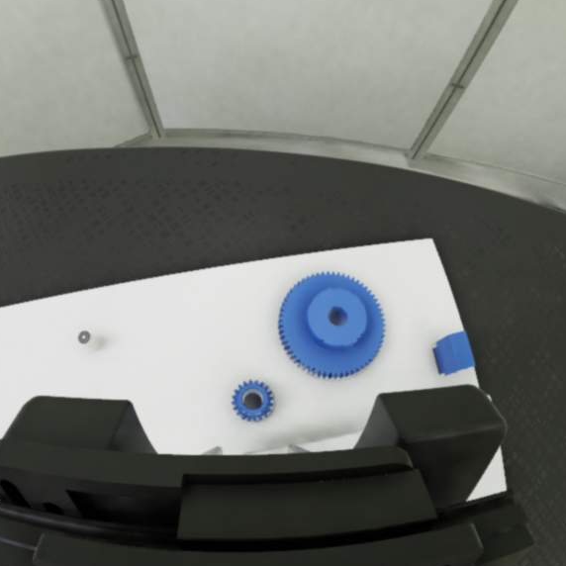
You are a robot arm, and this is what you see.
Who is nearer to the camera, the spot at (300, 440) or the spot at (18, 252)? The spot at (300, 440).
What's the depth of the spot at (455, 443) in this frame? Around 0.046 metres.
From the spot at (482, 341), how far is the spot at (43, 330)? About 0.291 metres apart.
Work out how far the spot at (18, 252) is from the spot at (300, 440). Around 0.238 metres.
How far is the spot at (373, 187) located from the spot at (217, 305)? Roughly 0.146 metres in a straight line.
